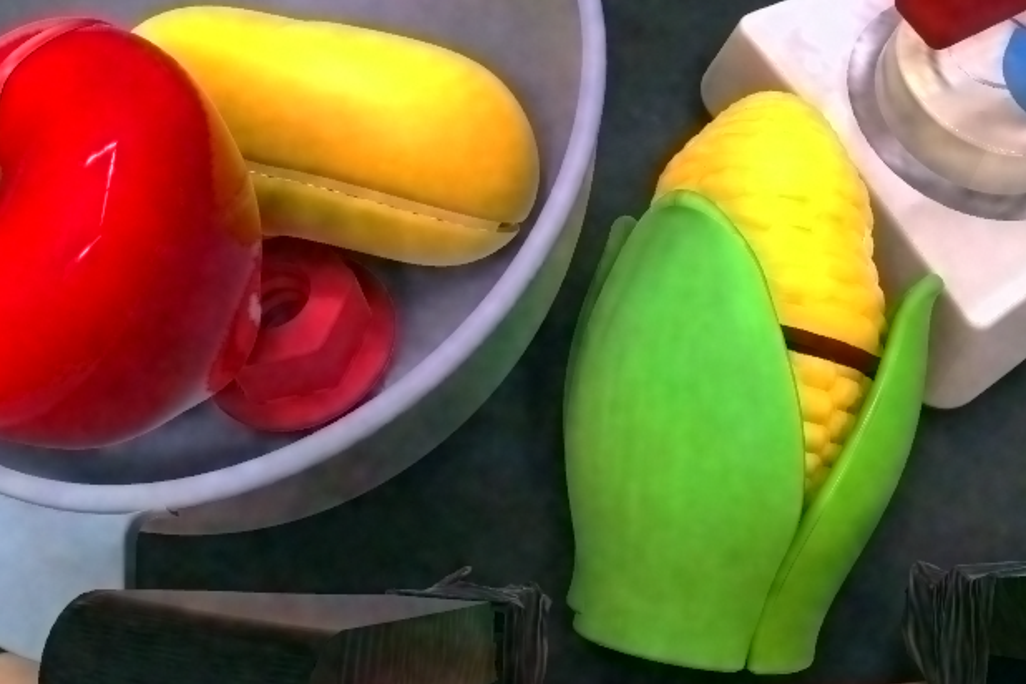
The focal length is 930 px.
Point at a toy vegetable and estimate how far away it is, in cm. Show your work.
Location: (656, 469)
Opposite edges: (684, 189), (684, 667)
Span in the image = 667 − 189 = 478 px
Physical span ≈ 5.7 cm
Distance = focal length × physical span ÷ span in the image = 930 × 5.7 ÷ 478 = 11.1 cm
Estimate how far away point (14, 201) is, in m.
0.08
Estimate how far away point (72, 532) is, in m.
0.09
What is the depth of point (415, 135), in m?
0.12
